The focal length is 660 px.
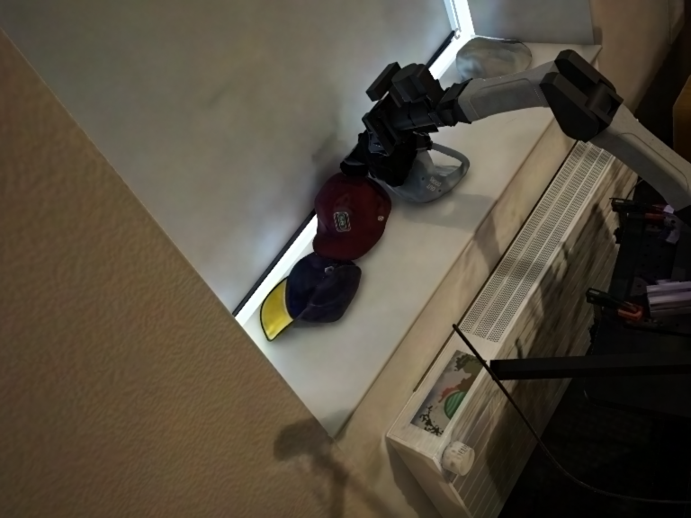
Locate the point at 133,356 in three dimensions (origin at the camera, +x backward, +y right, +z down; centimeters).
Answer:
(-86.3, -27.8, 12.8)

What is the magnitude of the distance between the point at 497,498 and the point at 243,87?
1130mm

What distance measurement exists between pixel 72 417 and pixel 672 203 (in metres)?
0.979

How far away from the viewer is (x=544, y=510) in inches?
69.32

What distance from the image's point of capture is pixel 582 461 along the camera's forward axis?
1.808m

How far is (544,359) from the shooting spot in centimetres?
82.8

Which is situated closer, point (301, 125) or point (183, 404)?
point (183, 404)

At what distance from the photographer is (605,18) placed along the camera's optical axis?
1.730m

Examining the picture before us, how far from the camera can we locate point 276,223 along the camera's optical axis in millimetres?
1535

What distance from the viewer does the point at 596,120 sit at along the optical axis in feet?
3.443

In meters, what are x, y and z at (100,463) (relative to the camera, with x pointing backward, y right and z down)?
(-0.864, -0.322, 0.269)

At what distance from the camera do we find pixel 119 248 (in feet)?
2.656

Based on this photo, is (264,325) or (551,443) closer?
(264,325)

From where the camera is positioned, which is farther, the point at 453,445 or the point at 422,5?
the point at 422,5

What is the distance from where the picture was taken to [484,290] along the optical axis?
5.056 feet

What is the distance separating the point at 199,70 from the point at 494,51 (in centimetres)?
83.4

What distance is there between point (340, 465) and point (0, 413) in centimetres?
70.3
